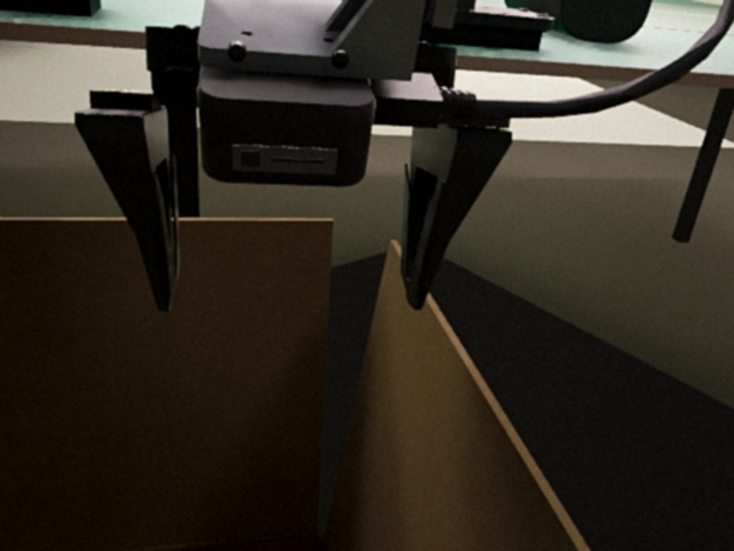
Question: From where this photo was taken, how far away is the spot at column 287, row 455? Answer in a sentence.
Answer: It's roughly 47.1 centimeters from the lens.

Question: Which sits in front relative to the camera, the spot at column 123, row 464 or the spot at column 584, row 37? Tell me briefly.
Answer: Should be the spot at column 123, row 464.

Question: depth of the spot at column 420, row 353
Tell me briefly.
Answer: 33.6 centimeters or so.

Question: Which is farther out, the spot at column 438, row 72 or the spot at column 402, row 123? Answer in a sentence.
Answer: I think the spot at column 438, row 72.

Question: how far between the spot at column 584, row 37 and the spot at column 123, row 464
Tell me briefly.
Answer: About 58.3 centimeters apart.

